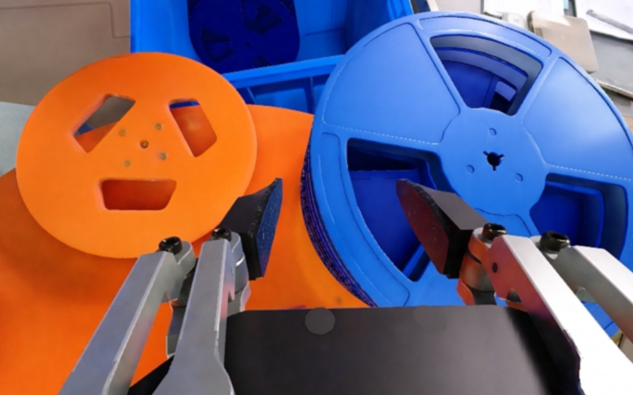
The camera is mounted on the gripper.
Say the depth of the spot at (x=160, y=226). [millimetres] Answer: 288
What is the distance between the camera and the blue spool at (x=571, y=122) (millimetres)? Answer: 242
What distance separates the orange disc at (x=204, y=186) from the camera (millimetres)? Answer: 304
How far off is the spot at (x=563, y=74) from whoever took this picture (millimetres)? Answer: 254
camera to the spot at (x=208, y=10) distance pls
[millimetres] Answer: 636
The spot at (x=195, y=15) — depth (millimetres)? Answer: 642
